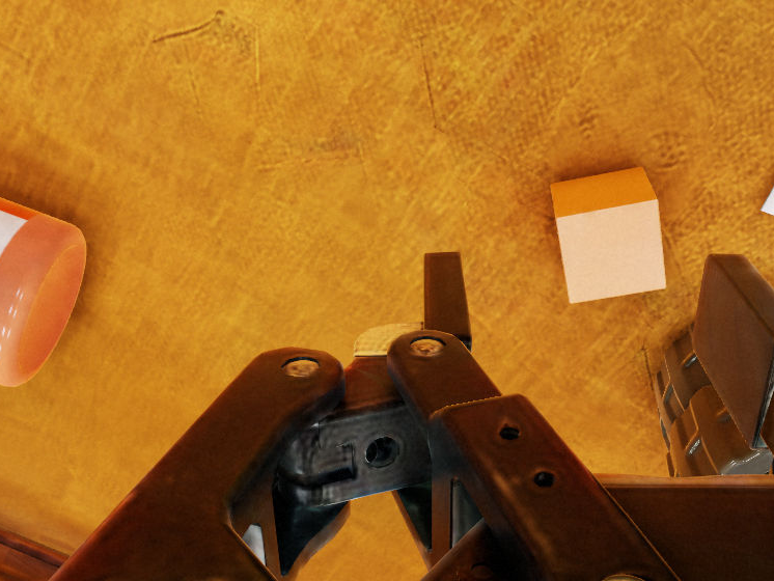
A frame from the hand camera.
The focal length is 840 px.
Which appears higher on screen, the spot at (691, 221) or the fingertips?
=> In the image, the spot at (691, 221) appears higher than the fingertips.
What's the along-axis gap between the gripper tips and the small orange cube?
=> The axial distance from the jaws to the small orange cube is 0.046m.
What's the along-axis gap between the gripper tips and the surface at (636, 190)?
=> The axial distance from the jaws to the surface at (636, 190) is 0.052m.
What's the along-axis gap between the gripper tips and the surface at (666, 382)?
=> The axial distance from the jaws to the surface at (666, 382) is 0.059m.
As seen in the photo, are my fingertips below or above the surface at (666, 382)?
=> In the photo, the fingertips are above the surface at (666, 382).
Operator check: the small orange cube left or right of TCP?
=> With respect to the fingers, the small orange cube is located on the right.
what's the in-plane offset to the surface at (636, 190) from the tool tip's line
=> Centering the claw on the surface at (636, 190) means moving it 0.024m right and 0.005m up.
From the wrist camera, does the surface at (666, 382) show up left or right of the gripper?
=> The lateral correction needed for the surface at (666, 382) is to the right.
